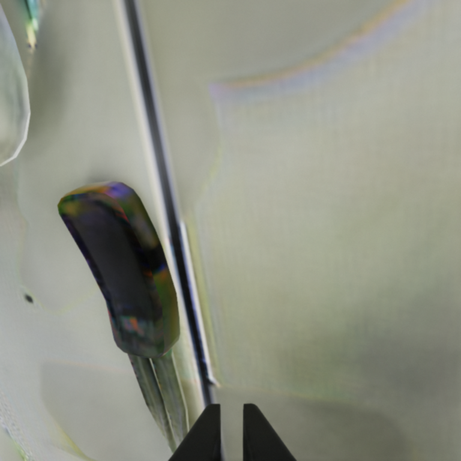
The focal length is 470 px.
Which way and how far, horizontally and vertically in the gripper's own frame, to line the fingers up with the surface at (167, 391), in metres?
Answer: Left by 0.022 metres / down by 0.021 metres.
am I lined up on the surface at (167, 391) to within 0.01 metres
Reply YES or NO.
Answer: NO.
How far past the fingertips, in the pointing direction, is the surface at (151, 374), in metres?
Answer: ~0.046 metres.
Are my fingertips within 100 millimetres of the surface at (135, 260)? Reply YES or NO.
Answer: YES.
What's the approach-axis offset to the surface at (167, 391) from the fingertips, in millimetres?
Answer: ~42 millimetres.
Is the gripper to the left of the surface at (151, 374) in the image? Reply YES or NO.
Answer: NO.
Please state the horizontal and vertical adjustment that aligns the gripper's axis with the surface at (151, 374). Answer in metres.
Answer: Left by 0.028 metres / down by 0.017 metres.
